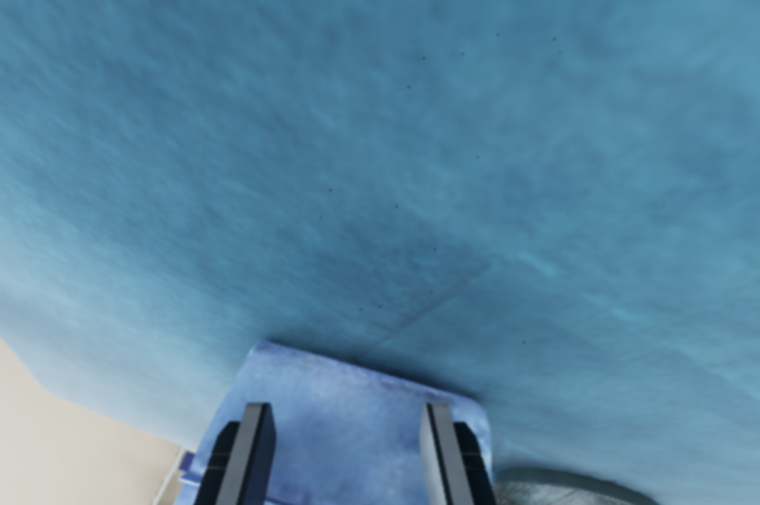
Operator: Which direction and how far sideways to align the fingertips with pixel [135, 231]? Use centimeters. Leave out the unit. Use signs: + is right.
Robot: -6.9
Operator: How far does the TCP still need to travel forward to reach the level of pixel [136, 342]? Use centimeters. Leave out the unit.
Robot: 9.2
Operator: How far forward is pixel [135, 231], measured from the fingertips along where the gripper points? Use centimeters. Leave out the unit.
Robot: 3.7
Operator: Q: lateral offset of pixel [136, 342] from the end effector's fingertips. Use centimeters. Leave out the unit. Count right as positive.
Robot: -12.5
